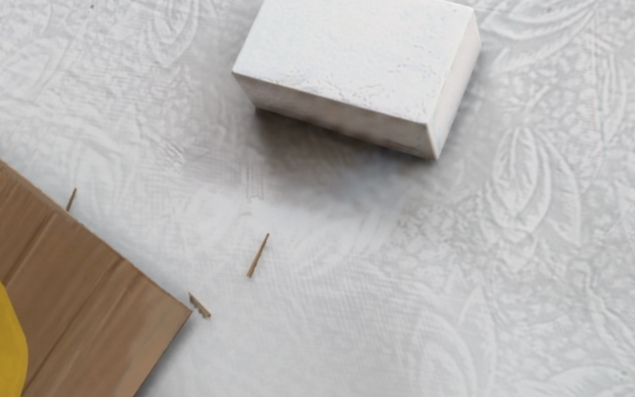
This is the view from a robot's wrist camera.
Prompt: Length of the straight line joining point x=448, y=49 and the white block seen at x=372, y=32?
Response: 0.036m

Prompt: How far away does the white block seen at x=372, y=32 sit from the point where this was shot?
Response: 0.366m

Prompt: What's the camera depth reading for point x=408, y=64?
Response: 0.356m

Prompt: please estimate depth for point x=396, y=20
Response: 0.364m

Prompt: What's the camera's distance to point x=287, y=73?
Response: 0.372m

